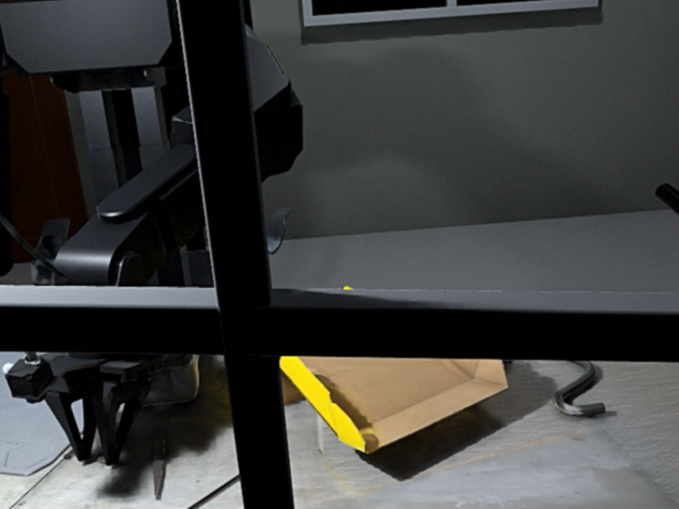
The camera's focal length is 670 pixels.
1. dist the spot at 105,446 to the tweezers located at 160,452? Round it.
approx. 0.05 metres
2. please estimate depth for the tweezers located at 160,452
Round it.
approx. 0.64 metres
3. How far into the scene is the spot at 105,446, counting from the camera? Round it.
approx. 0.62 metres
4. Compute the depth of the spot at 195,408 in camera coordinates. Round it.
approx. 0.72 metres
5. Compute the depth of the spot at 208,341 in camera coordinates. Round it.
approx. 0.32 metres
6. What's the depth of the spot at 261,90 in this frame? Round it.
approx. 0.80 metres
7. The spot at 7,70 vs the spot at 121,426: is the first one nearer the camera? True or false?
false
